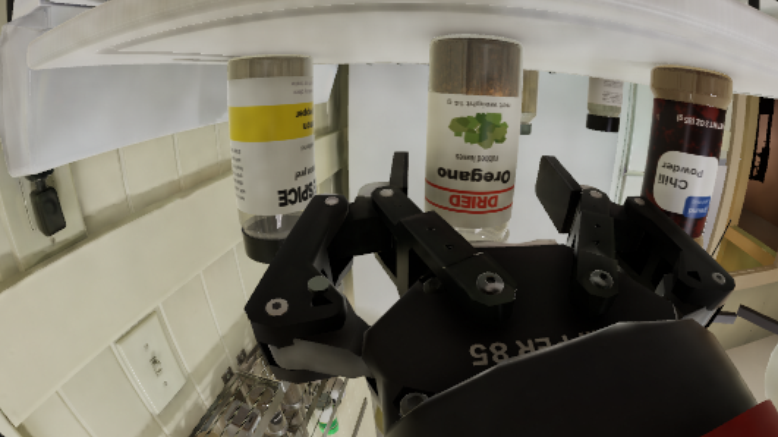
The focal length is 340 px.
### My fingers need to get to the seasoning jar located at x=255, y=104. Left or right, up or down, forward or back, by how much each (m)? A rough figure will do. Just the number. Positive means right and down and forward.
-0.13, -0.02, 0.05

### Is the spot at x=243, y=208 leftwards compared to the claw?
Yes.

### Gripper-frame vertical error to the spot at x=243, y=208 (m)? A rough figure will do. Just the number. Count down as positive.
0.05

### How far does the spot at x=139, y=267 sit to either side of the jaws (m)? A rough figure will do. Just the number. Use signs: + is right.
-0.31

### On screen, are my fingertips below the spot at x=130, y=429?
No.

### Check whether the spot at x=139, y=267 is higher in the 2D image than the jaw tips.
No.

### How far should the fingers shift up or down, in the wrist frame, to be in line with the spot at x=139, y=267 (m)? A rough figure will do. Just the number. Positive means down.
0.13

